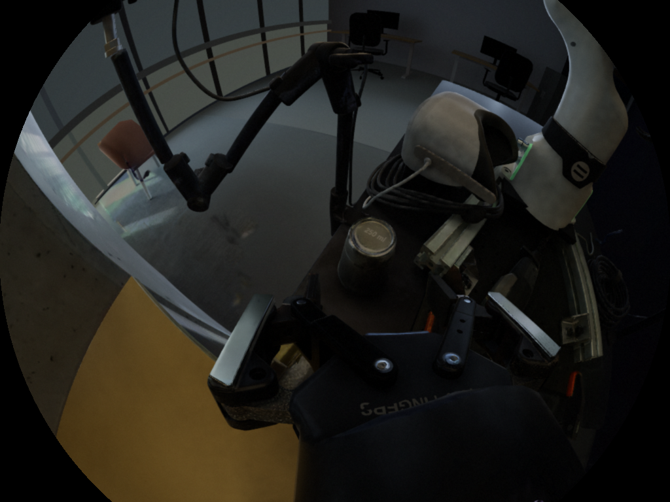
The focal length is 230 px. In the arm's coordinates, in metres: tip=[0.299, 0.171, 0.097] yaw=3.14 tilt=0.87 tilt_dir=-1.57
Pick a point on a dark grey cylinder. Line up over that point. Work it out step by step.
Dark grey cylinder: at (511, 283)
Going straight down, the gripper lands at: (359, 316)
Offset right in the image ≈ 0.183 m
Offset up in the image ≈ 0.016 m
Image right, in the arm's axes = (cos(yaw), sin(yaw)) = (cos(3.14), sin(3.14)) = (-1.000, 0.002)
Image up, in the arm's axes = (-sin(yaw), cos(yaw)) = (-0.002, -1.000)
Move = offset right × image right + offset up × image up = 0.183 × (-1.000, 0.002) + 0.016 × (-0.002, -1.000) = (-0.183, -0.016) m
Target = tip + move = (0.299, 0.171) + (-0.183, -0.016) = (0.116, 0.155) m
Length of the move = √((-0.183)² + (-0.016)²) = 0.184 m
Lined up before the move (within 0.02 m)? 0.184 ≥ 0.02, so no
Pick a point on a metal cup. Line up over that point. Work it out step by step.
Metal cup: at (368, 250)
Going straight down, the gripper lands at: (359, 316)
Offset right in the image ≈ 0.002 m
Offset up in the image ≈ 0.045 m
Image right, in the arm's axes = (cos(yaw), sin(yaw)) = (cos(3.14), sin(3.14)) = (-1.000, 0.002)
Image up, in the arm's axes = (-sin(yaw), cos(yaw)) = (-0.002, -1.000)
Move = offset right × image right + offset up × image up = 0.002 × (-1.000, 0.002) + 0.045 × (-0.002, -1.000) = (-0.002, -0.045) m
Target = tip + move = (0.299, 0.171) + (-0.002, -0.045) = (0.297, 0.126) m
Length of the move = √((-0.002)² + (-0.045)²) = 0.045 m
Lined up before the move (within 0.02 m)? 0.045 ≥ 0.02, so no
